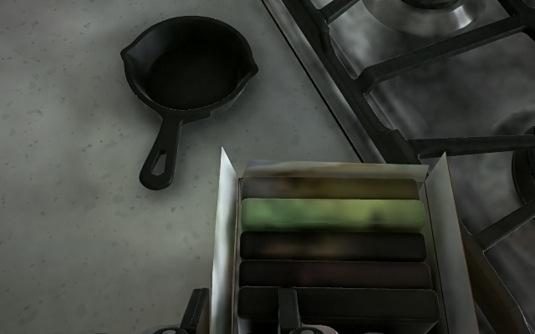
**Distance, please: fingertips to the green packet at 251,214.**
4.2 cm

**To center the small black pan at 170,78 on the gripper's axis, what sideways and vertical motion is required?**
left 6.5 cm; up 9.0 cm

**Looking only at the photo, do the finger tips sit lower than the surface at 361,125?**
yes

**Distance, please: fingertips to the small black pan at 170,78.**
24.6 cm

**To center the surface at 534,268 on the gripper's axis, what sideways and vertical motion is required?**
right 19.3 cm; down 4.0 cm

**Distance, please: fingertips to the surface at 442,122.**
28.5 cm

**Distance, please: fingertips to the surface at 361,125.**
21.2 cm

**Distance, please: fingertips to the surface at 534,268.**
25.3 cm

